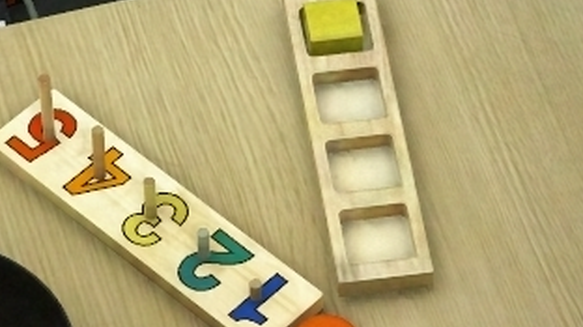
* **depth reading for the spot at <58, 187>:** 2.07 meters.
* **point-to-point distance the slotted wooden tray located at <376, 232>–the wooden number board located at <79, 184>:** 0.17 meters.
* **the wooden number board located at <79, 184> distance from viewpoint:** 2.07 meters.
* **the slotted wooden tray located at <376, 232> depth (from camera):** 2.06 meters.
